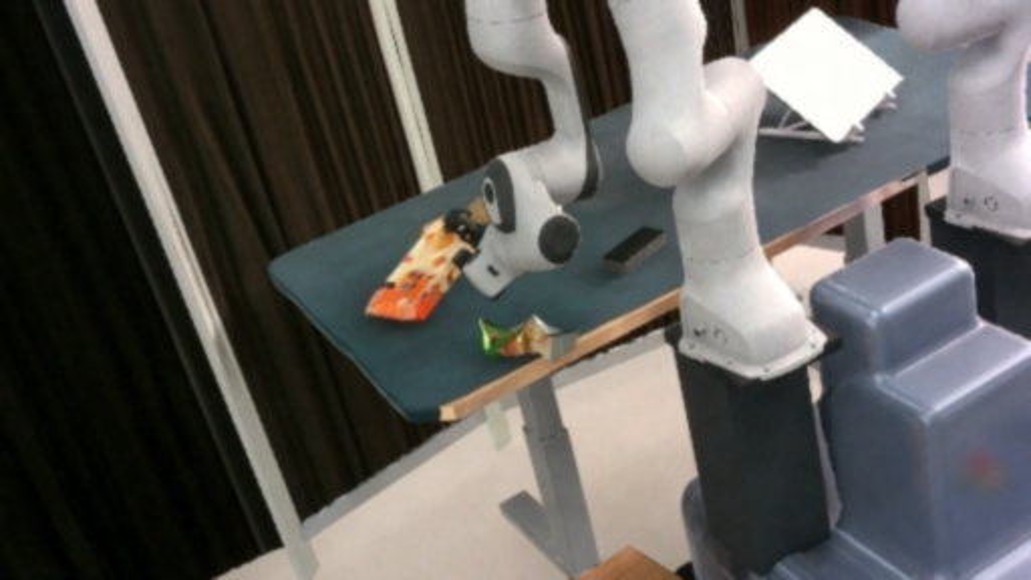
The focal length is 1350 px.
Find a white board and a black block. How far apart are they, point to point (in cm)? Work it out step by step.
White board: pixel (818, 45), depth: about 254.2 cm
Black block: pixel (653, 242), depth: about 225.0 cm
Offset in the image plane: about 51.2 cm
Depth offset = 254.2 - 225.0 = 29.2 cm
Distance = sqrt(offset in the image plane^2 + depth offset^2) = sqrt(51.2^2 + 29.2^2) = 58.9 cm
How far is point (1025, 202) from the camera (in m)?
2.00
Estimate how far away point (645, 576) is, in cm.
209.6
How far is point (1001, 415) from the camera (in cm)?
192.8
